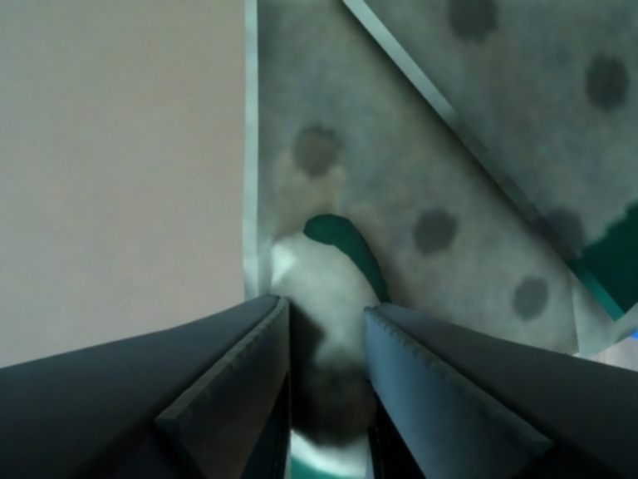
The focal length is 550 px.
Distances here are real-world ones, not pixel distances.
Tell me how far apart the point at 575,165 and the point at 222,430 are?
0.075m

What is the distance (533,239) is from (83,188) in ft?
0.897

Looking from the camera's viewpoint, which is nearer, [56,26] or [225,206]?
[56,26]

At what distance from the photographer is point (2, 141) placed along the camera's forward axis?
28.7 cm

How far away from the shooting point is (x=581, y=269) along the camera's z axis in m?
0.087

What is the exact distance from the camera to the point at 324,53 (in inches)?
3.20

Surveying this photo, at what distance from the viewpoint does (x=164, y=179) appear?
33.2 cm

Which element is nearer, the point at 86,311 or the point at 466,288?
the point at 466,288

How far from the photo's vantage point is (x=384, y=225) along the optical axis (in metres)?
0.089

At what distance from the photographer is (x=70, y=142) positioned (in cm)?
30.2

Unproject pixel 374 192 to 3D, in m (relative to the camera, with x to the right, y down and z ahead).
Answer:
(0.009, -0.007, 0.087)

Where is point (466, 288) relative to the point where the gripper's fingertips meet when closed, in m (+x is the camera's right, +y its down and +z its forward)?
(0.025, -0.007, 0.016)

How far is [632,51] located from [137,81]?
0.275 metres

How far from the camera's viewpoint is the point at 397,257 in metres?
0.091

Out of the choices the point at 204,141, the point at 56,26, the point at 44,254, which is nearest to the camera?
the point at 56,26

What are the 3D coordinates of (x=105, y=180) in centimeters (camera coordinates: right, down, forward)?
(-12.2, -3.4, 31.7)

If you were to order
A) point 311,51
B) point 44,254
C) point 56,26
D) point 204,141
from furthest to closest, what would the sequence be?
point 204,141 → point 44,254 → point 56,26 → point 311,51

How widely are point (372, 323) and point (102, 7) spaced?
291mm

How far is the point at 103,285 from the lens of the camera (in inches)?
13.07

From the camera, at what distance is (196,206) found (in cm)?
34.6

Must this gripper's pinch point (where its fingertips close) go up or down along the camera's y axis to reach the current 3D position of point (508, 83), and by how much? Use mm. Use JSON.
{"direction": "up", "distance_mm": 39}

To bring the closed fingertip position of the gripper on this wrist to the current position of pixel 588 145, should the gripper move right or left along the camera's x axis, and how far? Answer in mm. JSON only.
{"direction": "right", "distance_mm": 41}

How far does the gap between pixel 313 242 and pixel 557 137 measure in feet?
0.134

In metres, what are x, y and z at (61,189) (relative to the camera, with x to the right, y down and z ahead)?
(-0.143, -0.028, 0.307)

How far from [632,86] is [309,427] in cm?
7.3

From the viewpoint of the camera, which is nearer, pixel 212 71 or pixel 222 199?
pixel 212 71

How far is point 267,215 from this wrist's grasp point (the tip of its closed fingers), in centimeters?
2.1
